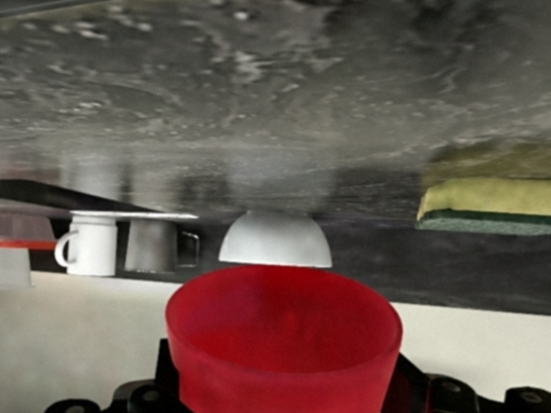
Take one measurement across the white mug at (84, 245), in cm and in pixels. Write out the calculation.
Real size ≈ 9.4 cm
Opposite edges: (57, 244), (116, 247)
Size in pixels = √((116 - 57)² + (247 - 244)²) = 59 px
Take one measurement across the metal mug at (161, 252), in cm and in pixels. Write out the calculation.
Real size ≈ 8.0 cm
Opposite edges: (160, 272), (163, 219)
Size in pixels = √((163 - 160)² + (272 - 219)²) = 53 px
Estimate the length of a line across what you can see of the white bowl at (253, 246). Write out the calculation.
Real size ≈ 9.9 cm
Opposite edges: (226, 234), (326, 240)
Size in pixels = √((326 - 226)² + (240 - 234)²) = 100 px
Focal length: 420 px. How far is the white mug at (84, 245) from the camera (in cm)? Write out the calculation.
Distance = focal length · real size / size in pixels = 420 · 9.4 / 59 = 66.9 cm
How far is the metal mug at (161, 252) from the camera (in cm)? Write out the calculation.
Distance = focal length · real size / size in pixels = 420 · 8.0 / 53 = 63.4 cm
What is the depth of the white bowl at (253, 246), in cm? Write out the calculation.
Distance = focal length · real size / size in pixels = 420 · 9.9 / 100 = 41.6 cm
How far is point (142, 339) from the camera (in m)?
0.762
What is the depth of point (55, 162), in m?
0.237
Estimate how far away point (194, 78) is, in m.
0.110
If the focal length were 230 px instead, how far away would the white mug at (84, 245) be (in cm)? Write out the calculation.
Distance = focal length · real size / size in pixels = 230 · 9.4 / 59 = 36.6 cm
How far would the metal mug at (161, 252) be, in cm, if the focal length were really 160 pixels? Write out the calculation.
Distance = focal length · real size / size in pixels = 160 · 8.0 / 53 = 24.2 cm
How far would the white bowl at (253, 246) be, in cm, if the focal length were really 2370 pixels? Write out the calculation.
Distance = focal length · real size / size in pixels = 2370 · 9.9 / 100 = 234.6 cm
